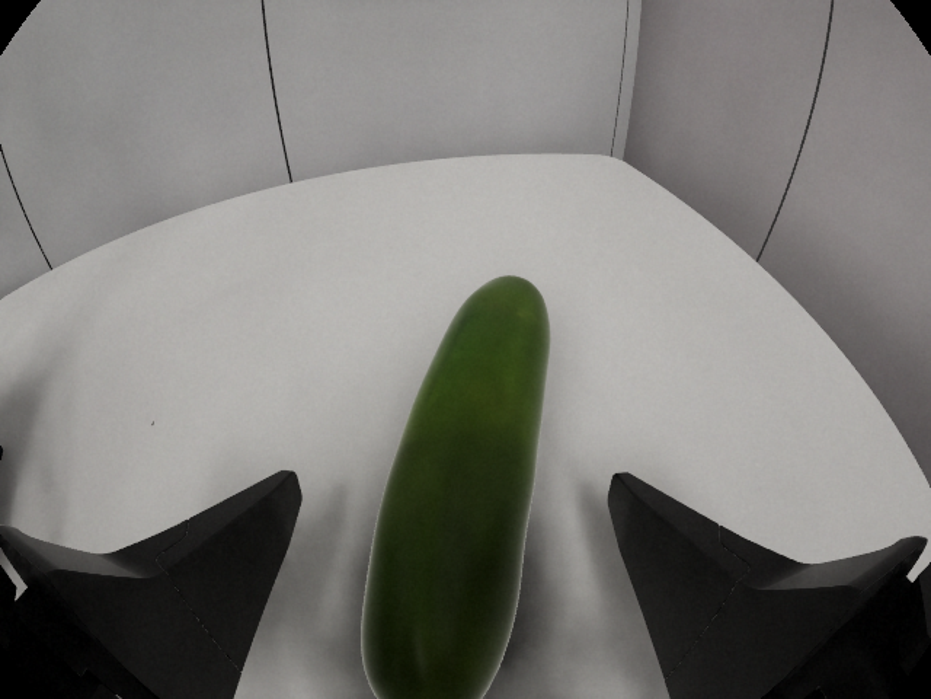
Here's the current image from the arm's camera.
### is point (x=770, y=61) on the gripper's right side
yes

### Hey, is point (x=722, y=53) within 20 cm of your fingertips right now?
no

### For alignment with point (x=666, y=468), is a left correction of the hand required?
no

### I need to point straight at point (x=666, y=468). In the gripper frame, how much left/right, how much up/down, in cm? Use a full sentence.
The sideways and vertical offset from the gripper's axis to point (x=666, y=468) is 8.7 cm right and 2.2 cm down.

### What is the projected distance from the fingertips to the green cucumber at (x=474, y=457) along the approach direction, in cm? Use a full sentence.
The along-axis distance from the fingertips to the green cucumber at (x=474, y=457) works out to 0.6 cm.

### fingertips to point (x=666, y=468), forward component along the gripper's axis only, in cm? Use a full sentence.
Measured along the approach axis, the fingertips are short of point (x=666, y=468) by 3.6 cm.

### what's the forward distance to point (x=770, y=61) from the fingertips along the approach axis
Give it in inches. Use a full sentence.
Along the gripper's pointing direction, point (x=770, y=61) lies ahead of the fingertips by 6.2 in.

